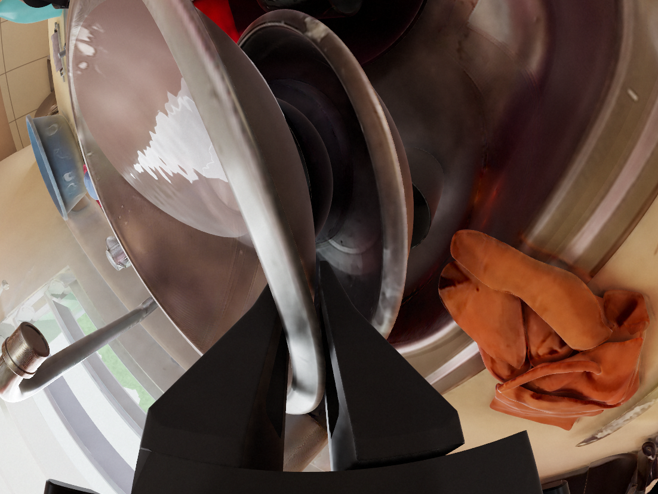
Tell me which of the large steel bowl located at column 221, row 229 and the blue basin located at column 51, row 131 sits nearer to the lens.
large steel bowl
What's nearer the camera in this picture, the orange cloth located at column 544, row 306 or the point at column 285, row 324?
point at column 285, row 324
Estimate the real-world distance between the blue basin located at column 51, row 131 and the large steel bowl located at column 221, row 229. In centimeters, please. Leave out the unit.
45.2
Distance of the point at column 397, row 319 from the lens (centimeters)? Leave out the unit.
24.5
